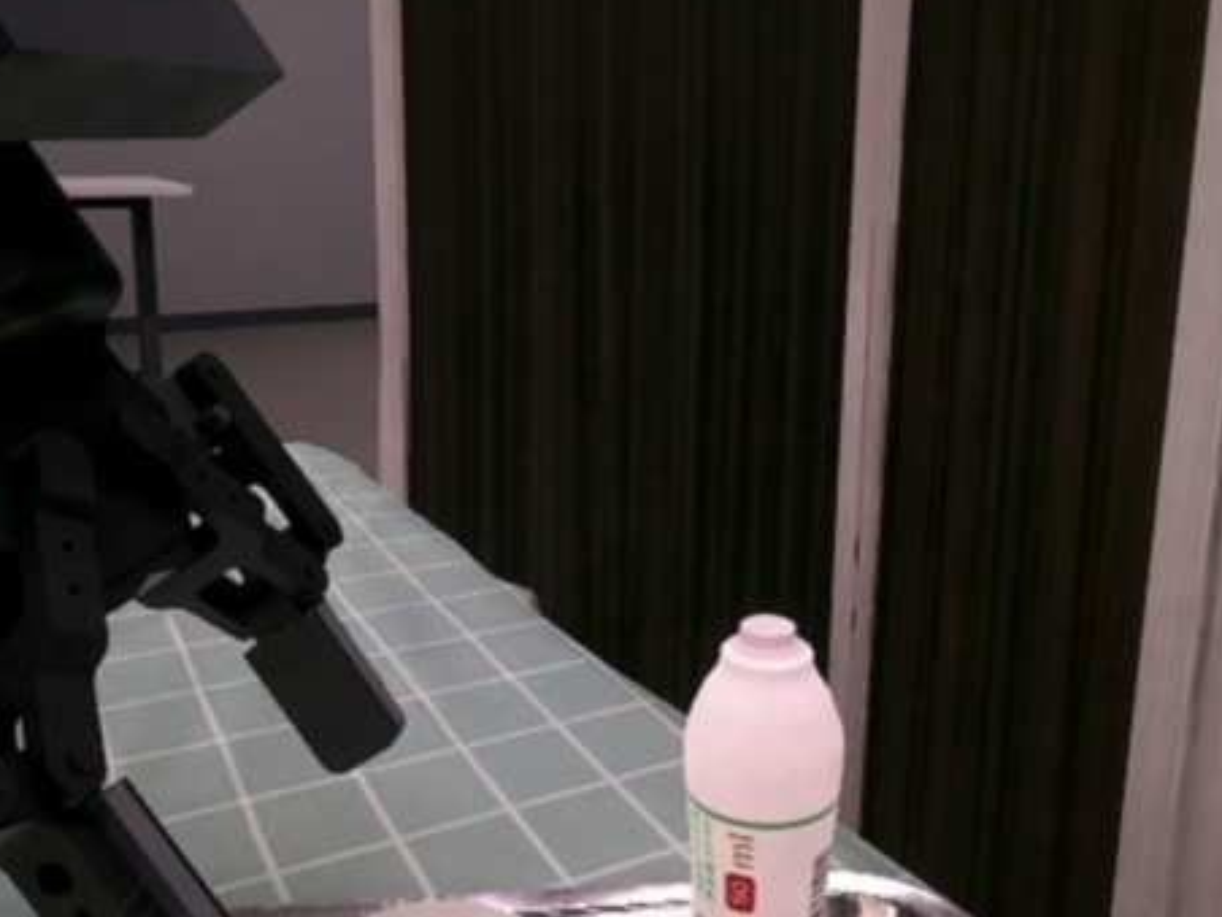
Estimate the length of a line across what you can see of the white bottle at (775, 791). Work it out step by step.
Real span: about 3.3 cm
Edges: (687, 791), (840, 791)
Span in the image = 840 - 687 = 153 px
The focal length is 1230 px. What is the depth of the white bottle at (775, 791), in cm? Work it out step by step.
Depth = focal length * real span / span in the image = 1230 * 3.3 / 153 = 26.5 cm
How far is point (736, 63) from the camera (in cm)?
96.5
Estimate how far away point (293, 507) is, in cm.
30.6
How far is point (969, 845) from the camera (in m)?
0.745
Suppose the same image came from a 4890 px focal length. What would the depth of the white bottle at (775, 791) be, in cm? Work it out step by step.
Depth = focal length * real span / span in the image = 4890 * 3.3 / 153 = 105.5 cm
